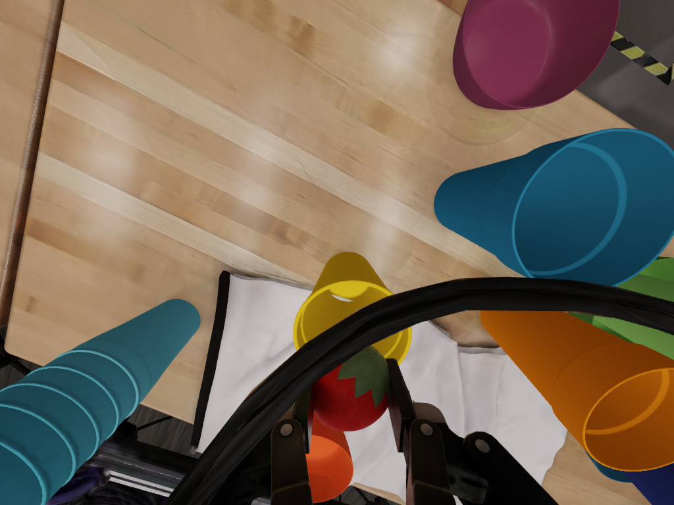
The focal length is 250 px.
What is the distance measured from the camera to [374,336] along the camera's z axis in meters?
0.061

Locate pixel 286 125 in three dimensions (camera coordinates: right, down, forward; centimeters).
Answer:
(-5.3, -13.3, 26.0)

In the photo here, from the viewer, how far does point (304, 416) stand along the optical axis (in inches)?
4.08

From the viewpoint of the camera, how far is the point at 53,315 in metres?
0.322

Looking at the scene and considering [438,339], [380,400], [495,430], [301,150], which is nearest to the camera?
[380,400]

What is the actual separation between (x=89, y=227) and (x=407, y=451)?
389 millimetres

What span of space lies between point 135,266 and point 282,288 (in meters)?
0.184

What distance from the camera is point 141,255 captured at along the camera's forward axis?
300 millimetres

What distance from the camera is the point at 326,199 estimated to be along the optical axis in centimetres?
27.9

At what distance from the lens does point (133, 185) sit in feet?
0.913

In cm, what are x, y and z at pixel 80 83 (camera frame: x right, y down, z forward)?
(-26.2, -17.3, 25.3)

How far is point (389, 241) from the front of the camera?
0.291 meters

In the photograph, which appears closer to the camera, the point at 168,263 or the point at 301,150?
the point at 301,150

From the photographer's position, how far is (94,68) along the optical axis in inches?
9.80

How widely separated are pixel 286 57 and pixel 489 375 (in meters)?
0.424

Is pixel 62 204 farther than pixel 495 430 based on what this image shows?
No
